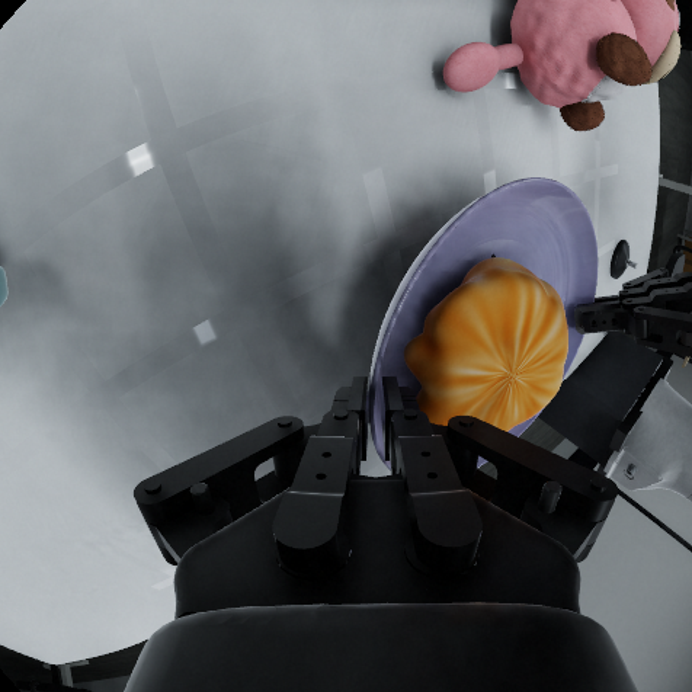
Question for the scene: gripper goes 3.4 cm ahead in its facing direction — is the pink doll at (550, 47) still beyond it? no
Give the lateral move that would center the gripper on the pink doll at (550, 47). (in centimeters) Just the number. Use signs: + is left. -9.8
What vertical offset, in the gripper frame, lies between the pink doll at (550, 47) and the gripper's approach axis (centimeters)? Just the number. Count down as positive. -19.3
